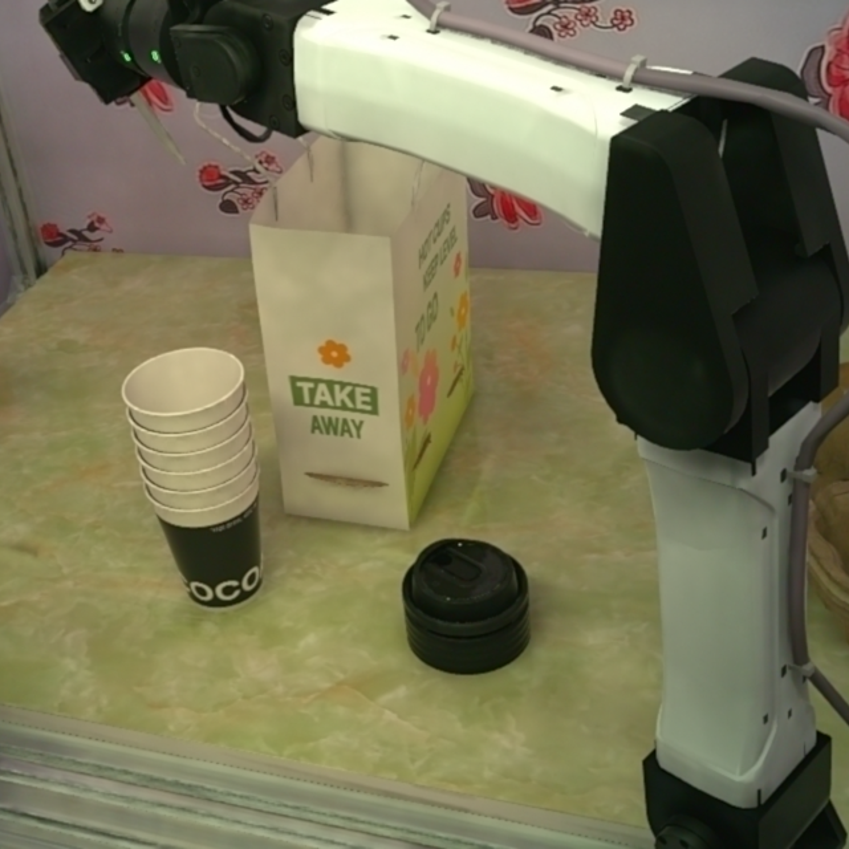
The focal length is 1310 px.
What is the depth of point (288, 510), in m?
1.099
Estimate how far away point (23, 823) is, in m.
0.879
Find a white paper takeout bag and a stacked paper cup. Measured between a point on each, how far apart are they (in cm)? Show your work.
White paper takeout bag: at (369, 307), depth ≈ 95.3 cm
Stacked paper cup: at (199, 390), depth ≈ 97.7 cm
Gap across the image ≈ 13.9 cm
Depth gap = 97.7 − 95.3 = 2.4 cm
Total distance = √(gap across the image² + depth gap²) = √(13.9² + 2.4²) = 14.1 cm
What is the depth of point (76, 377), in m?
1.345
